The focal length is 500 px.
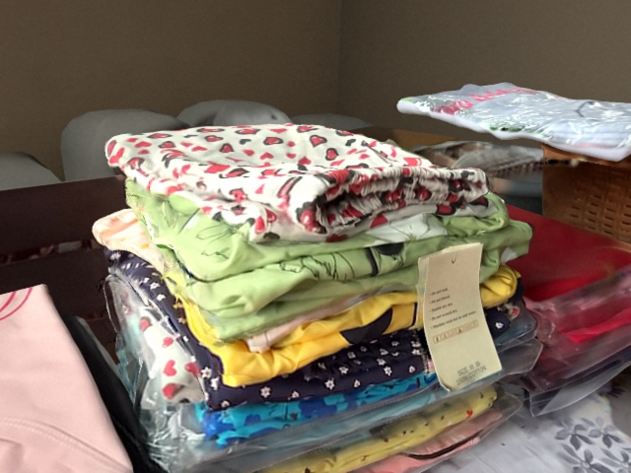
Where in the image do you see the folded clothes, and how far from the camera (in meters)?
[461,336], 0.344 meters

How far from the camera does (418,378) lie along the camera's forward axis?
0.357 meters

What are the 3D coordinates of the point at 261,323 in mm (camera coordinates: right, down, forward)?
(-31, 51, 291)

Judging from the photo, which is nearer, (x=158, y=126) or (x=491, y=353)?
(x=491, y=353)

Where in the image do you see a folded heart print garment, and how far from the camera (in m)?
(280, 173), 0.316 m

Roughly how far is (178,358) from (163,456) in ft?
0.191

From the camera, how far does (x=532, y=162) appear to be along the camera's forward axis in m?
1.613

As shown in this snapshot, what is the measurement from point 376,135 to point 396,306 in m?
1.597

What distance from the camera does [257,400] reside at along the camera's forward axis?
30.1cm

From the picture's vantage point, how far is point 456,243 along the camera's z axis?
0.339 metres

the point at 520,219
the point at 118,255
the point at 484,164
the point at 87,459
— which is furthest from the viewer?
the point at 484,164

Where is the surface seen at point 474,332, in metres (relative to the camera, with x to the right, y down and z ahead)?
(0.112, 0.068, 0.349)

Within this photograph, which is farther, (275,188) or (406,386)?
(406,386)

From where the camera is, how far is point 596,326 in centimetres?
43.9

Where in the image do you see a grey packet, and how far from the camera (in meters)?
(499, 117), 0.444 meters

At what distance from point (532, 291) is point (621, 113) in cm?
16.4

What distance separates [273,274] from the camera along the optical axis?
28.0 centimetres

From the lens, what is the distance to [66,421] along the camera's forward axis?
302mm

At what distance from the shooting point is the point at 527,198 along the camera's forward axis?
1.254 m

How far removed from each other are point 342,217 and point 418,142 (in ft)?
4.918
